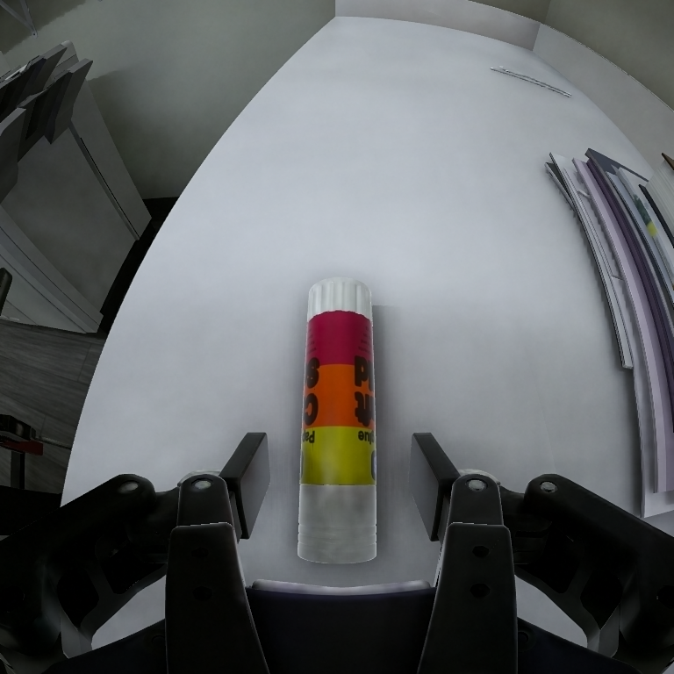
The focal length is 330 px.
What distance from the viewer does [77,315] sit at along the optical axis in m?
0.879

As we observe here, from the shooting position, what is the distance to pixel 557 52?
1.524ft

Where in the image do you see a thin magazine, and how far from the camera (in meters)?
(621, 193), 0.172 meters

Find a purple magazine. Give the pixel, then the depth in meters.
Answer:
(629, 236), 0.163 meters

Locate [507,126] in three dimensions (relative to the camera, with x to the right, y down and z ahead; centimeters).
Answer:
(18.9, -23.2, 28.0)

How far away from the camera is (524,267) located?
185mm

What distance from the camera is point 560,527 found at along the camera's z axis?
0.197 ft

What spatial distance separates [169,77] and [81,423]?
4.101 ft

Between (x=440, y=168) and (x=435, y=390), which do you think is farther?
(x=440, y=168)

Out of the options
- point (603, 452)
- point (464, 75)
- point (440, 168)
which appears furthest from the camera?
point (464, 75)

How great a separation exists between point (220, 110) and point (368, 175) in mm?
1096

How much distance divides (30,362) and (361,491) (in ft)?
5.664

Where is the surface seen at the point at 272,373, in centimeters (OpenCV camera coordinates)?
(-3.1, 1.7, 15.4)

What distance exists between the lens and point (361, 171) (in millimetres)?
225

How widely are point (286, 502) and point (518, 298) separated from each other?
0.542 ft

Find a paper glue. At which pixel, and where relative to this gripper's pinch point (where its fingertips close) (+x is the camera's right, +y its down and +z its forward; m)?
(333, 302), offset (-0.002, -0.059, 0.019)

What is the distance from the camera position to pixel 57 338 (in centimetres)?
112.2

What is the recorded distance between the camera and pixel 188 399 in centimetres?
14.8

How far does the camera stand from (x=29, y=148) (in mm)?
532

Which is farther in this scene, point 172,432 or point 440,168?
point 440,168

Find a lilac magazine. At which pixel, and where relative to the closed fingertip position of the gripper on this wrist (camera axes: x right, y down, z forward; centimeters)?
[622,258], offset (19.4, -9.8, 4.2)
